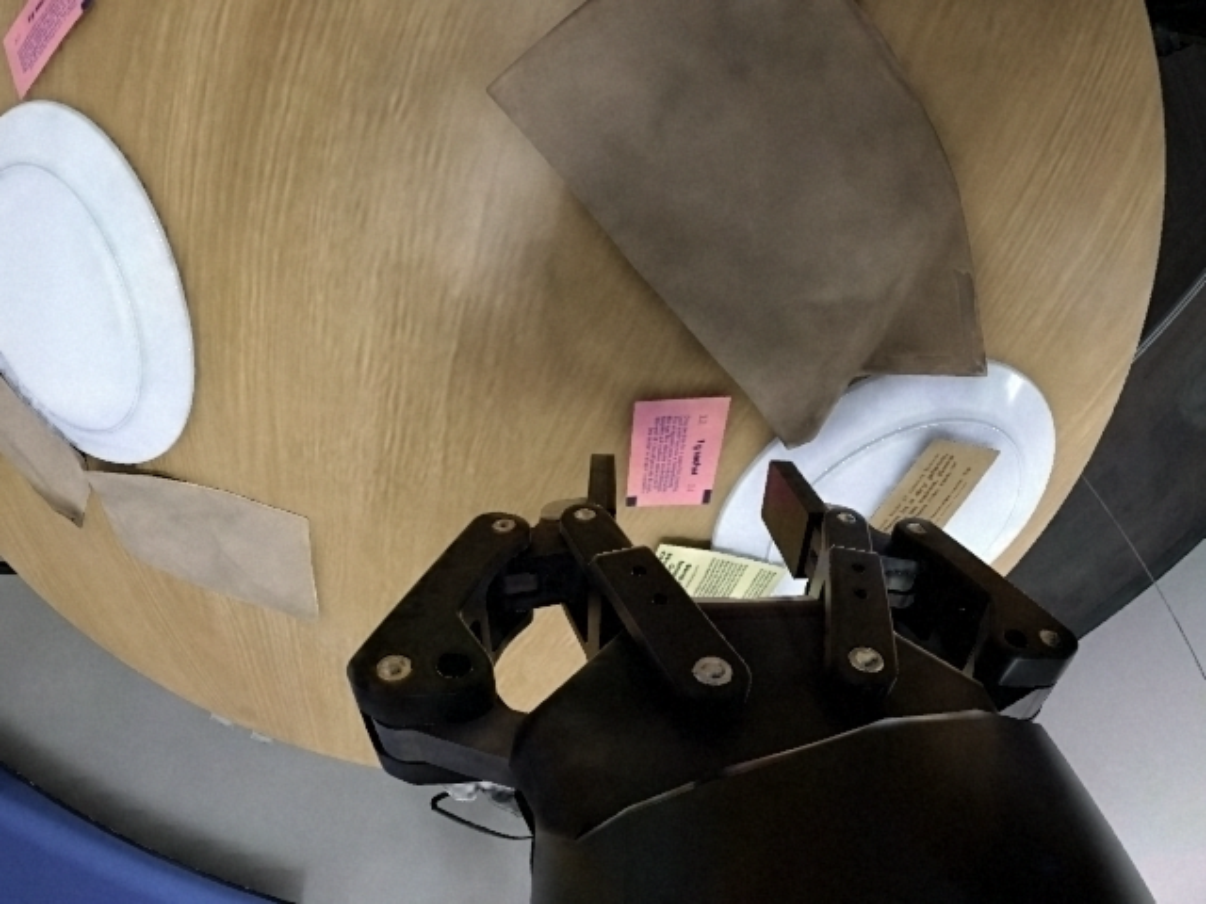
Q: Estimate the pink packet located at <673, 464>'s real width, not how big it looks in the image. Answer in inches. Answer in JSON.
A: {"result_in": 1.3}
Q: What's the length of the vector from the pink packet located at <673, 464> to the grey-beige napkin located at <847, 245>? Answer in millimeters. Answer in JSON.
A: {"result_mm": 101}
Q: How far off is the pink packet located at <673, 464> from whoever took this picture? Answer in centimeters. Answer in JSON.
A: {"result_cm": 20.0}
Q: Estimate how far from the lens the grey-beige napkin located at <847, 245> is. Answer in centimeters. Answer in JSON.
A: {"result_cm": 14.2}
